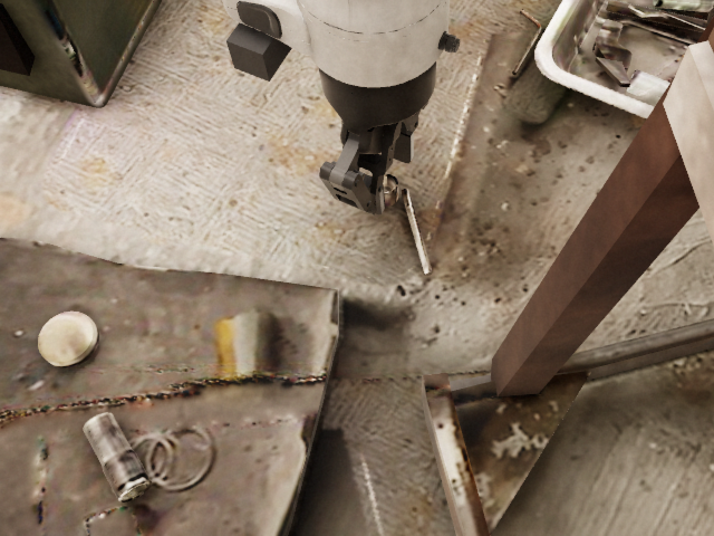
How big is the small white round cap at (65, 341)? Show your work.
Real size ≈ 4.0 cm
Edges: (47, 360), (89, 318)
Size in the image = √((89 - 47)² + (360 - 318)²) = 59 px
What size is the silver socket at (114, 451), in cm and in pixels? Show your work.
Real size ≈ 6.1 cm
Edges: (96, 415), (138, 497)
Size in the image = √((138 - 96)² + (497 - 415)²) = 92 px
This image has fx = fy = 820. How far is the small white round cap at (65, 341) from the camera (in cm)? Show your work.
Depth = focal length × real size / size in the image = 820 × 4.0 / 59 = 55.6 cm
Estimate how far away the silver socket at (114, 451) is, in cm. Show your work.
Depth = focal length × real size / size in the image = 820 × 6.1 / 92 = 54.4 cm
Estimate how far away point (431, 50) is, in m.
0.469
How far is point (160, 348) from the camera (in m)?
0.595
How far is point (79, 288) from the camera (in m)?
0.615
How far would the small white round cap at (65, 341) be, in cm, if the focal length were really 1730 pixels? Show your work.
Depth = focal length × real size / size in the image = 1730 × 4.0 / 59 = 117.3 cm
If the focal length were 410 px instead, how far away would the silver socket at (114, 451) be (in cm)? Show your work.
Depth = focal length × real size / size in the image = 410 × 6.1 / 92 = 27.2 cm
